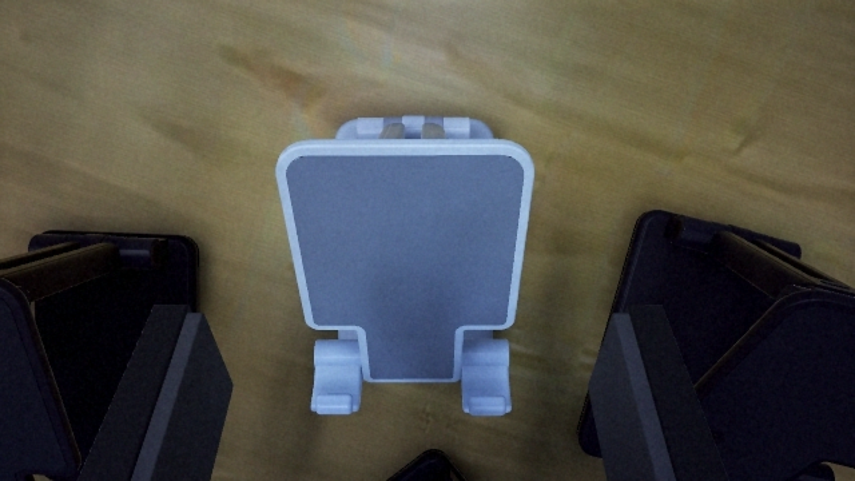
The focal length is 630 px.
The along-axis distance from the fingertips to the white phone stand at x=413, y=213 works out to 4.5 centimetres.
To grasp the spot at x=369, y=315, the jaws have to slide left.
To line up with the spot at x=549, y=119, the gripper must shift right.
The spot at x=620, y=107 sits 17.9 centimetres from the gripper's fingertips.
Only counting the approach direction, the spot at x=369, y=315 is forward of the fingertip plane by 4.2 centimetres.
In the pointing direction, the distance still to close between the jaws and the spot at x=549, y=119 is 14.8 centimetres.
